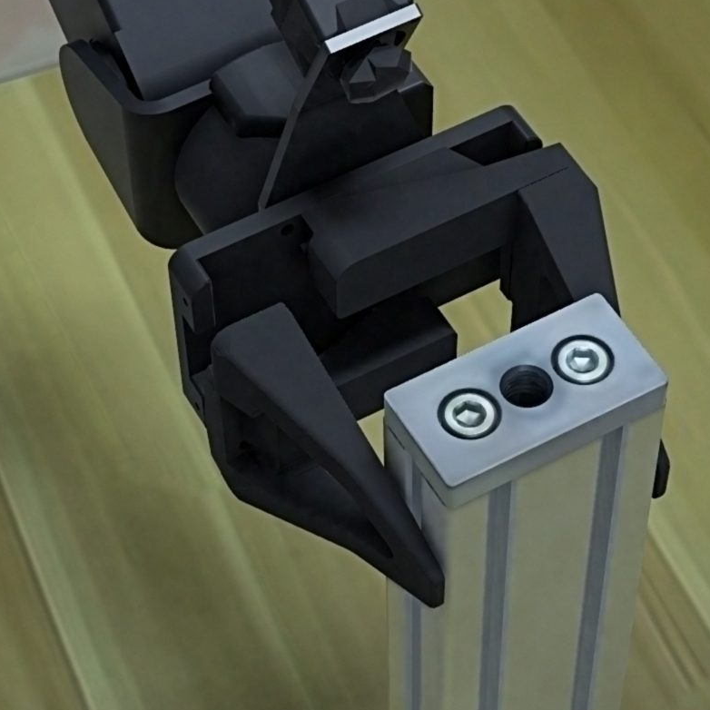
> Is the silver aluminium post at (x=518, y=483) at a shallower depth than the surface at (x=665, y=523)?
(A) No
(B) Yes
B
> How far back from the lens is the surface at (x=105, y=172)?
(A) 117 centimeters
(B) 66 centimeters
B
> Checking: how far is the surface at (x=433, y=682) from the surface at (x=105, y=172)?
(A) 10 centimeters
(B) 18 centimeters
B
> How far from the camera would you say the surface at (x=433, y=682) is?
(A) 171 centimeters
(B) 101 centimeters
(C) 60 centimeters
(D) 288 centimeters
C
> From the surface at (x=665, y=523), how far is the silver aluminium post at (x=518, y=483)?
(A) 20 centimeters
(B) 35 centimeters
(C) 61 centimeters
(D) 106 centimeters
B
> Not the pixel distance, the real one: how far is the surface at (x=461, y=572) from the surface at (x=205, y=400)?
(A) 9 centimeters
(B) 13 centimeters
A
